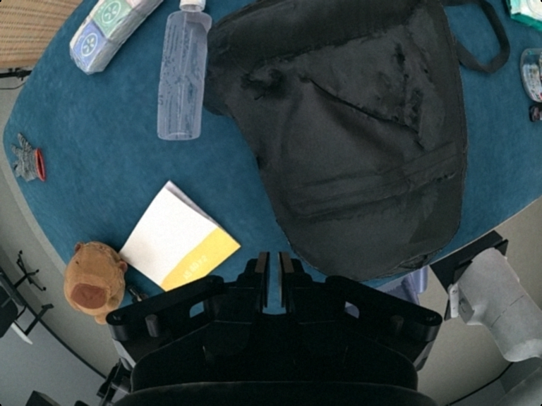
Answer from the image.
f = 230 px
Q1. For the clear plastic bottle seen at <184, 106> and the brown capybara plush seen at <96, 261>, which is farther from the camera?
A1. brown capybara plush

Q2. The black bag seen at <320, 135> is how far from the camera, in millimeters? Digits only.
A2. 226

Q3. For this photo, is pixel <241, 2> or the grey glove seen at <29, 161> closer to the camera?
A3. pixel <241, 2>

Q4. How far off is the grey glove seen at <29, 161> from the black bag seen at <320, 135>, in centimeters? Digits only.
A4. 60.3

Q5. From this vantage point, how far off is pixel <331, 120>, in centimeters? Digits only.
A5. 22.0

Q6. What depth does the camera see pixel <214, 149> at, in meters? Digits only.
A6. 0.302

